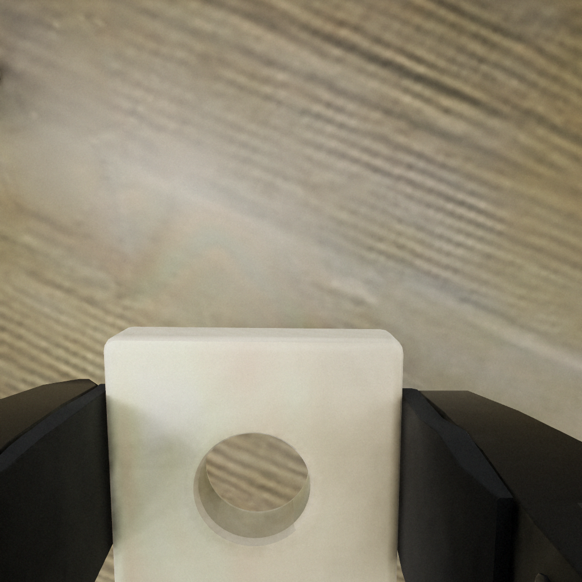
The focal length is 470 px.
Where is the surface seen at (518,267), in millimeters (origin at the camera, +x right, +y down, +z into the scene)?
(73, -7, 153)

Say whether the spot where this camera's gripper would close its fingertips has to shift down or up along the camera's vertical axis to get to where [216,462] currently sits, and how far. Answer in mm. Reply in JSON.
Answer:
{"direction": "down", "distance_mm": 32}

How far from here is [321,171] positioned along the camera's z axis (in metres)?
0.149

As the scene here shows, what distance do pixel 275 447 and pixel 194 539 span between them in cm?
9.3

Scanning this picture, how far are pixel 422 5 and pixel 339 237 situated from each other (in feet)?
0.243

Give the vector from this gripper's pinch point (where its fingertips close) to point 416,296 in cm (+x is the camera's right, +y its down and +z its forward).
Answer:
(4.6, -2.5, 7.6)

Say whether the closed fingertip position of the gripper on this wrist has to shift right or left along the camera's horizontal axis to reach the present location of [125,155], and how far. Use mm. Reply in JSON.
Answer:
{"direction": "left", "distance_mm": 47}

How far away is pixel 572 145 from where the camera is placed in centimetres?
14.8

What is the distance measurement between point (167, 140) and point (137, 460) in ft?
0.357

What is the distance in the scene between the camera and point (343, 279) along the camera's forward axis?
153 mm

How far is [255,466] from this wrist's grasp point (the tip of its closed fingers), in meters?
0.090

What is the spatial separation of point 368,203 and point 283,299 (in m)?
0.041

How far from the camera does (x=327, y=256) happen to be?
15.2 centimetres

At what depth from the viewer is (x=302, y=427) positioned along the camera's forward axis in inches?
2.64

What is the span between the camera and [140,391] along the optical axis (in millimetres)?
66

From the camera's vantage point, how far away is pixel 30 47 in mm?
145

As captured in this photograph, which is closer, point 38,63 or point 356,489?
point 356,489

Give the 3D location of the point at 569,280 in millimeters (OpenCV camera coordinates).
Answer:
(90, -3, 153)

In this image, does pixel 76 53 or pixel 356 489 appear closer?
pixel 356 489

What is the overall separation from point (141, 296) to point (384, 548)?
0.366 ft

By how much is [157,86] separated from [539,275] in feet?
0.444

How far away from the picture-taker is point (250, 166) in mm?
149

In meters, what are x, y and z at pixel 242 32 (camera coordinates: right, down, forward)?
(-0.015, -0.079, 0.144)

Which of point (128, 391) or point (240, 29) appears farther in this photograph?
point (240, 29)

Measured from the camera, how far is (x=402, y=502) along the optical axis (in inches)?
2.66
